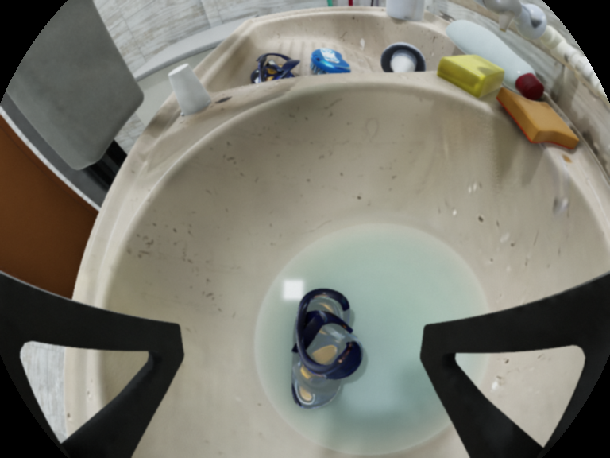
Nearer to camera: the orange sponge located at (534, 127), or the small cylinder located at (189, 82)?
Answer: The orange sponge
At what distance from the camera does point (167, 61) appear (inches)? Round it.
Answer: 24 in
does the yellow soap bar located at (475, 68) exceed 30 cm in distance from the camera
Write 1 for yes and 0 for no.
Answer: 0
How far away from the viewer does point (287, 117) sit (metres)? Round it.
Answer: 0.20 m
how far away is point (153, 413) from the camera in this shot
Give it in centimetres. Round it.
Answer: 4 cm
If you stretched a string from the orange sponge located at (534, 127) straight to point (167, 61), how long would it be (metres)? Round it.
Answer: 1.05 m
